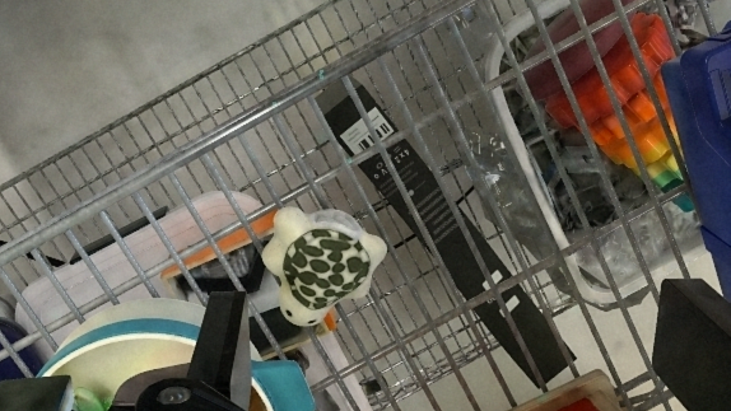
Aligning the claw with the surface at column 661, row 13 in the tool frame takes 15.1 centimeters to the right and 4.7 centimeters up.
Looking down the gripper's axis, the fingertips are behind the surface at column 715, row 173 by 19.7 centimeters.
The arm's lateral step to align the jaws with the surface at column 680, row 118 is 16.1 centimeters to the right.
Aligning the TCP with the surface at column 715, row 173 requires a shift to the right.
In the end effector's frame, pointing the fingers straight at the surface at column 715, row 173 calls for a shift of 16.8 centimeters to the right and 2.6 centimeters down.
